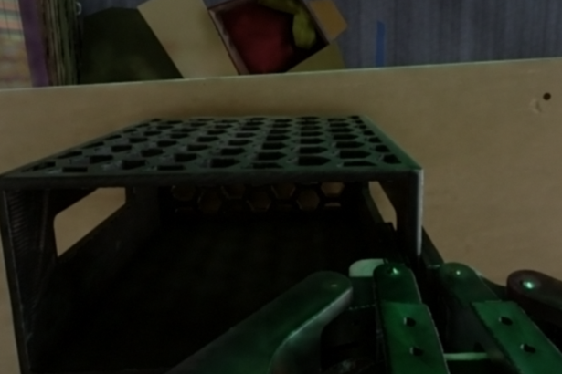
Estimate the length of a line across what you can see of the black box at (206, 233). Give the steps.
True size ≈ 14.0 cm
Edges: (10, 307), (412, 157)
Size in the image = sqrt((412 - 10)^2 + (307 - 157)^2) = 429 px
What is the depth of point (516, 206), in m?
0.283
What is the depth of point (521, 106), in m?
0.271
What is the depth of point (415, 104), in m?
0.269
